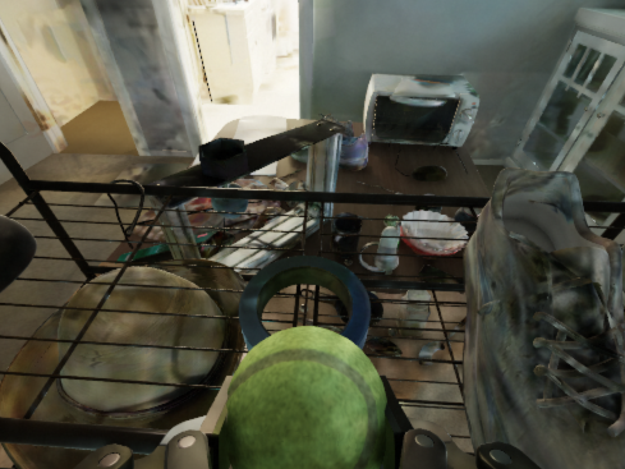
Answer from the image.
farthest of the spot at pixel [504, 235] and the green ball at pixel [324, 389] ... the spot at pixel [504, 235]
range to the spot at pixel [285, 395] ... 9.9 cm
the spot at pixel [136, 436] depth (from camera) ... 20.1 cm
